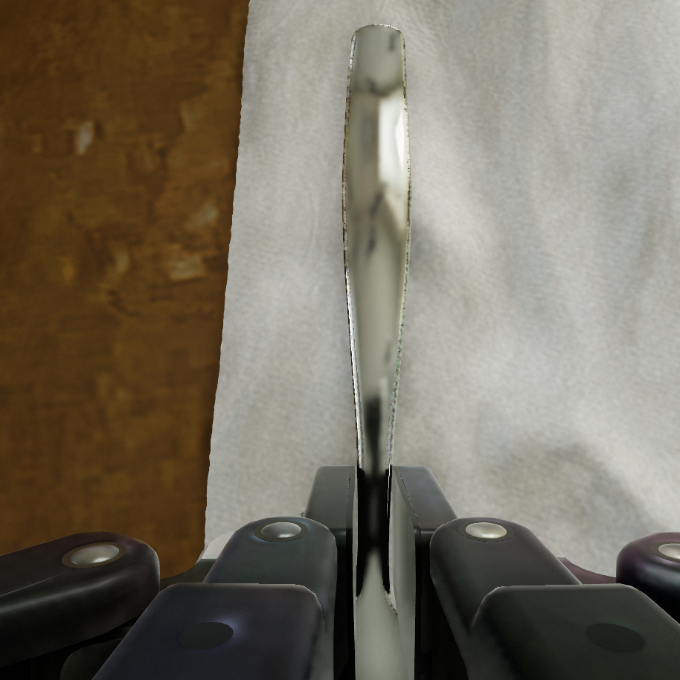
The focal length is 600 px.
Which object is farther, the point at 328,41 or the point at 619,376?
the point at 328,41

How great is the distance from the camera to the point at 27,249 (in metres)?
0.17

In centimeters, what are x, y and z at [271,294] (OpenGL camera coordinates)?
(-1.8, 1.2, -16.0)

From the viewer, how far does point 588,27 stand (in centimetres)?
17.1

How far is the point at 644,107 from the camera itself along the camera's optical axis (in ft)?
0.54

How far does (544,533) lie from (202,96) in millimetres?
152

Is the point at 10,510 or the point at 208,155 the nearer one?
the point at 10,510

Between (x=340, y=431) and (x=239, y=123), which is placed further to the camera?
(x=239, y=123)

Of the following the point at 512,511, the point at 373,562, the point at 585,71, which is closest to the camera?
the point at 373,562

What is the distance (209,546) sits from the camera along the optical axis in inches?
3.04

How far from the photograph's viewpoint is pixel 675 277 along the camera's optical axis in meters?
0.15

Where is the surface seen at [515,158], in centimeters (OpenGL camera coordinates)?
(4.8, 5.0, -16.5)

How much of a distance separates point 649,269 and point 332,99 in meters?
0.10

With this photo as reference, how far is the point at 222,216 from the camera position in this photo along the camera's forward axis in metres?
0.17

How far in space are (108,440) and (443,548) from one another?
0.12m

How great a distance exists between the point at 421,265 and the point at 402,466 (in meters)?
0.06

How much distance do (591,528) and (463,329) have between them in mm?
57

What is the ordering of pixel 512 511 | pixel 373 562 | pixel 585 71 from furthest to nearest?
pixel 585 71
pixel 512 511
pixel 373 562

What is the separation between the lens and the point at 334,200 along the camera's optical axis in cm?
16.5

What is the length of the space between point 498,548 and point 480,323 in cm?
10.1

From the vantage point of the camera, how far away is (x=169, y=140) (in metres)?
0.17

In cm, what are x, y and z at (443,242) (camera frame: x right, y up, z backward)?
(2.6, 2.5, -15.5)

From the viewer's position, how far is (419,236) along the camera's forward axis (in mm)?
156
